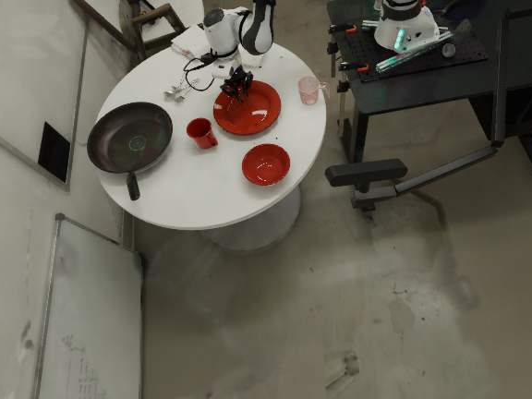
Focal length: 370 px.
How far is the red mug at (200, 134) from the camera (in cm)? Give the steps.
True span ~ 11.4 cm
Opposite edges: (195, 119), (206, 149)
Span in pixels = sqrt((206 - 195)**2 + (149 - 119)**2) = 32 px
Distance from the camera = focal length * true span / span in pixels = 370 * 11.4 / 32 = 131.8 cm
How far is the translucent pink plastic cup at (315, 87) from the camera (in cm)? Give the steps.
True span ~ 10.7 cm
Opposite edges: (299, 94), (325, 83)
Span in pixels = sqrt((325 - 299)**2 + (94 - 83)**2) = 28 px
Distance from the camera = focal length * true span / span in pixels = 370 * 10.7 / 28 = 141.4 cm
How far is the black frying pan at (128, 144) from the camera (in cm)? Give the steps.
True span ~ 30.7 cm
Opposite edges: (110, 172), (151, 102)
Span in pixels = sqrt((151 - 110)**2 + (172 - 102)**2) = 81 px
Distance from the camera = focal length * true span / span in pixels = 370 * 30.7 / 81 = 140.2 cm
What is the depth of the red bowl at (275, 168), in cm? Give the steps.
True span ~ 16.3 cm
Opposite edges: (242, 164), (290, 164)
Span in pixels = 290 - 242 = 48 px
Distance from the camera = focal length * true span / span in pixels = 370 * 16.3 / 48 = 125.6 cm
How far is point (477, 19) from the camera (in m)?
1.39
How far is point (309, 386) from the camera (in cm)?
165.0
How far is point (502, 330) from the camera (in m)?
1.70
